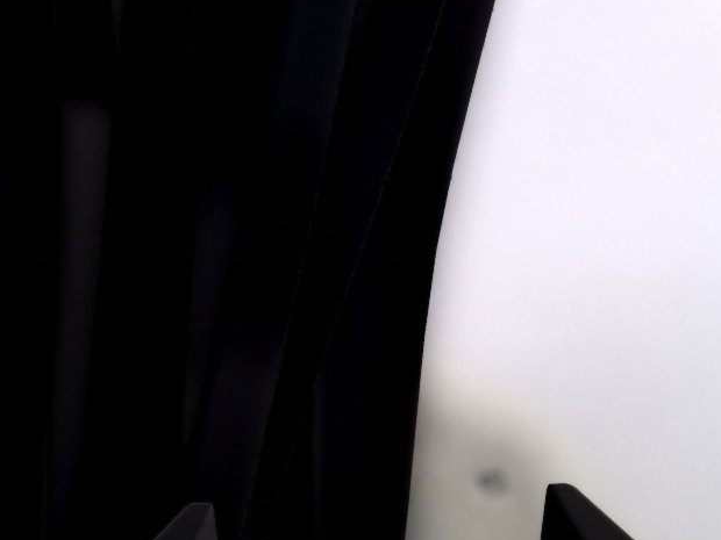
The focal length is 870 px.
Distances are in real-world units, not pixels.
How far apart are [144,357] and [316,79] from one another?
0.08 meters

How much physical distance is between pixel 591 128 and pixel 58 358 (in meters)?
0.15

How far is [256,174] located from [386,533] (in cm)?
9.6

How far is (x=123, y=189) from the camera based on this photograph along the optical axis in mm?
216

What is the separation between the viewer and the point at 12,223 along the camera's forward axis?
21.4cm

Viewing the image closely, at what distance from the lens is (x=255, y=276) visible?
211 millimetres

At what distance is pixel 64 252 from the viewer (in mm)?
224

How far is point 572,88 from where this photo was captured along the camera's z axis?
229 mm

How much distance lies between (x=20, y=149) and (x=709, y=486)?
197mm

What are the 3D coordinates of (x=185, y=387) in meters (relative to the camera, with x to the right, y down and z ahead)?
(-0.044, 0.030, 0.218)

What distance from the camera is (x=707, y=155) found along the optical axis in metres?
0.23

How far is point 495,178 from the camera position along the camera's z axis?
22.9cm

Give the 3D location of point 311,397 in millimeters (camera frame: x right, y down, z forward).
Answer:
(-13, 33, 222)

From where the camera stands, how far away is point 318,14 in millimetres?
211

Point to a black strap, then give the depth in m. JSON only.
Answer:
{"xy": [287, 98], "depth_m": 0.211}
